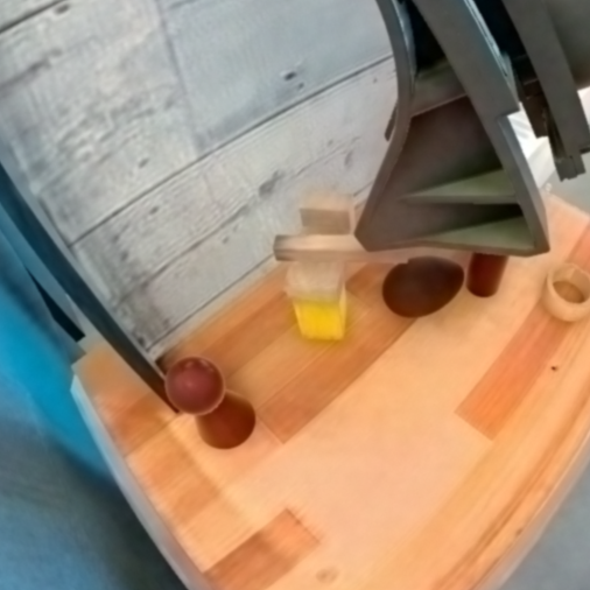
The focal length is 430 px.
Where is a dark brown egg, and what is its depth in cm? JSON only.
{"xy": [434, 273], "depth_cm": 25.6}
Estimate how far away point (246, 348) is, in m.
0.280
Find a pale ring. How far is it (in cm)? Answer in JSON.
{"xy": [560, 269], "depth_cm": 26.8}
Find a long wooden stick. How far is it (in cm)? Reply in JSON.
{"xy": [323, 250], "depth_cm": 21.9}
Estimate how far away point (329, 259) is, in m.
0.223
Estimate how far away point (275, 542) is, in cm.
18.8
